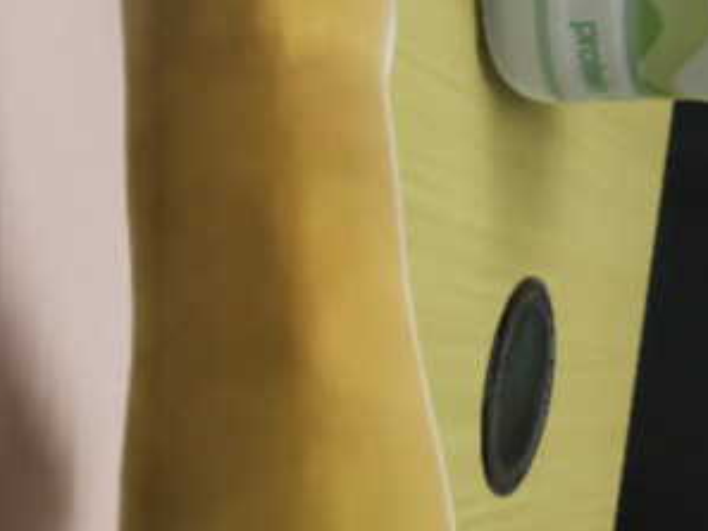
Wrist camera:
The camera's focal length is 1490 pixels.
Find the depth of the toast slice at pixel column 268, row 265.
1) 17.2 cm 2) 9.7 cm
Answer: 2
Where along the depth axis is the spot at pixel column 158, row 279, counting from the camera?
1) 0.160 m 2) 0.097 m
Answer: 2
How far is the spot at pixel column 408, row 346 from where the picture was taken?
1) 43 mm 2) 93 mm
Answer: 2
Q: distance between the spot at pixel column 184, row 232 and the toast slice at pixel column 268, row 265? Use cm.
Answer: 0.7 cm
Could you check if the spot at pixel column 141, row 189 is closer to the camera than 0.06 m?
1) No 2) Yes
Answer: 1
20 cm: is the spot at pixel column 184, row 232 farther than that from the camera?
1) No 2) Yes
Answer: 1
